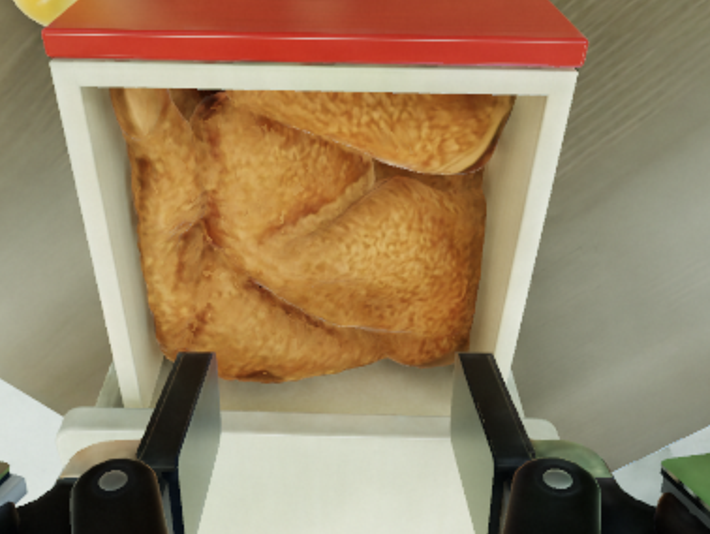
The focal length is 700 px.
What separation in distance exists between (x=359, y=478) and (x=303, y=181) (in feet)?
0.29

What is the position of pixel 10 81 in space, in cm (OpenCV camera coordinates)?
(-12.4, -6.6, 24.8)

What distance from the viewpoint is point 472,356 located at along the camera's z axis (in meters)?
0.14

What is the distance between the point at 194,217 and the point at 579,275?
178mm

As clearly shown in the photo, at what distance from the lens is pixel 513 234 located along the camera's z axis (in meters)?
0.18

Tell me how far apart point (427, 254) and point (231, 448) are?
0.261 ft

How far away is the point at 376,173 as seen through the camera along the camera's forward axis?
21.6 centimetres

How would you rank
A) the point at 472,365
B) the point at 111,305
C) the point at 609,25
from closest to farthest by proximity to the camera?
the point at 472,365 < the point at 111,305 < the point at 609,25

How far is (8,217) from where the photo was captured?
0.920ft

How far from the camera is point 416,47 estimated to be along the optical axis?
14.8cm

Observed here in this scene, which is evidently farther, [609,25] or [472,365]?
[609,25]

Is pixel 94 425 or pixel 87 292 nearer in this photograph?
pixel 94 425

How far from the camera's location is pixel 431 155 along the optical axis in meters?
0.19

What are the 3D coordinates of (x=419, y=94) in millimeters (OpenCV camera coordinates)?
(17, -44, 182)

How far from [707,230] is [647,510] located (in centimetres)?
21.9

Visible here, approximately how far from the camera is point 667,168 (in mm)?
274

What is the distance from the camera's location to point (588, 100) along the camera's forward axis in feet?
0.84
